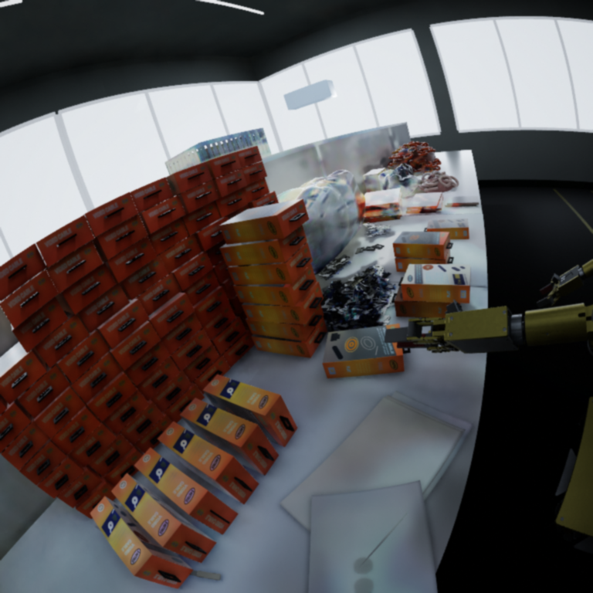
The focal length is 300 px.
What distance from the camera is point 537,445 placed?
819 millimetres

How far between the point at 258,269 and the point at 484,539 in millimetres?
1153

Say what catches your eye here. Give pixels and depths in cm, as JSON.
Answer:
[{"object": "white rectangular panel", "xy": [364, 519], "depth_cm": 31.7}, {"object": "orange box", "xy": [357, 345], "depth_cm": 58.2}]

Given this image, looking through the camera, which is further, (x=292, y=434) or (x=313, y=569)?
(x=292, y=434)

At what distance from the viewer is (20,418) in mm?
307

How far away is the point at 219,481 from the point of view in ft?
1.14

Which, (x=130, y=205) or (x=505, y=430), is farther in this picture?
(x=505, y=430)

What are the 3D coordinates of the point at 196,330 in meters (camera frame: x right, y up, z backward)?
(-0.220, -0.074, -0.621)

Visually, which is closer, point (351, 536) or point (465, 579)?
point (351, 536)

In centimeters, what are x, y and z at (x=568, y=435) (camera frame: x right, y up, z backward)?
(114.9, -58.8, -76.5)

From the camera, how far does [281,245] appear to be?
546 mm

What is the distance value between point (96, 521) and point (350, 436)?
0.45m

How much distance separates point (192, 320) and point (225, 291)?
128 mm

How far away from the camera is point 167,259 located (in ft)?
1.87

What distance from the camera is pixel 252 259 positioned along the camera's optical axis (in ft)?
1.95

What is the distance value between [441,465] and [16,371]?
680mm

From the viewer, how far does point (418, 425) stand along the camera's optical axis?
42.6 centimetres

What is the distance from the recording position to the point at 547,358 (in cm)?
113.2
